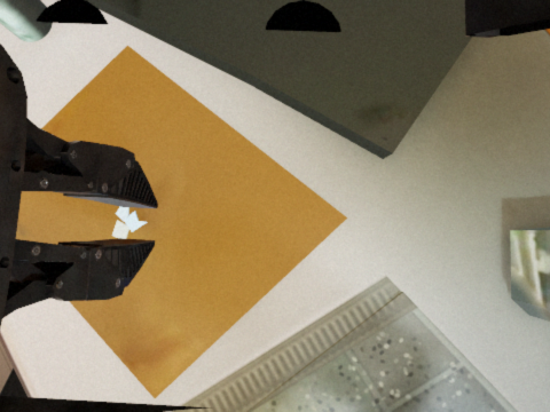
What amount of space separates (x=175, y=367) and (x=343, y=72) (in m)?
0.260

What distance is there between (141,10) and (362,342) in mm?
313

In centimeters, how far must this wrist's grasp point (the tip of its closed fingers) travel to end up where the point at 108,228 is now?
4.1

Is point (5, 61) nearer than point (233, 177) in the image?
Yes

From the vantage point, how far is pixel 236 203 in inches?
8.70

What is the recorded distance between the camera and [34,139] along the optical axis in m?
0.088

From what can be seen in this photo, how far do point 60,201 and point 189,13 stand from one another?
0.617ft

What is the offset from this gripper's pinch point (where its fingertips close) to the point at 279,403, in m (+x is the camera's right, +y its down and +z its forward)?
(0.102, 0.134, 0.017)

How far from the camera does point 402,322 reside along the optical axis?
0.221m

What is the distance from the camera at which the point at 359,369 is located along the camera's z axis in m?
0.216

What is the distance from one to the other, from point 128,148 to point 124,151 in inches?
3.36

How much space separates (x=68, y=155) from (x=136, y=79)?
0.157m

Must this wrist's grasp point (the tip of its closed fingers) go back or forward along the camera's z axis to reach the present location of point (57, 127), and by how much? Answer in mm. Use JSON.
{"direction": "forward", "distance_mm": 24}

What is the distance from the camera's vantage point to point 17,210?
0.209ft

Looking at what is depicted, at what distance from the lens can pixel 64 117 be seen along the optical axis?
0.218m

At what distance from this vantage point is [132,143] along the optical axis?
0.220 m

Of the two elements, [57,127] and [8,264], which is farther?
[57,127]

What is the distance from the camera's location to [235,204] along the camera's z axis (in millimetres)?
221

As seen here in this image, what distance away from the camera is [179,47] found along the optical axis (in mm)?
228

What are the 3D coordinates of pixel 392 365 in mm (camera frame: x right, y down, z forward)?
(83, 117, 218)

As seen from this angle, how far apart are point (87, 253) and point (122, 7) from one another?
0.213 meters

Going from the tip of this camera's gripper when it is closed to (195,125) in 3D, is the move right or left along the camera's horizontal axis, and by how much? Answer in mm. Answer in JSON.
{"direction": "right", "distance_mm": 34}

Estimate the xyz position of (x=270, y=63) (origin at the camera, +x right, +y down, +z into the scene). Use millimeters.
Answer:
(-5, -111, 218)

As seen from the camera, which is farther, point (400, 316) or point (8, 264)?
point (400, 316)

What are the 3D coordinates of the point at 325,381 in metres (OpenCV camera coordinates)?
(0.035, 0.130, 0.213)
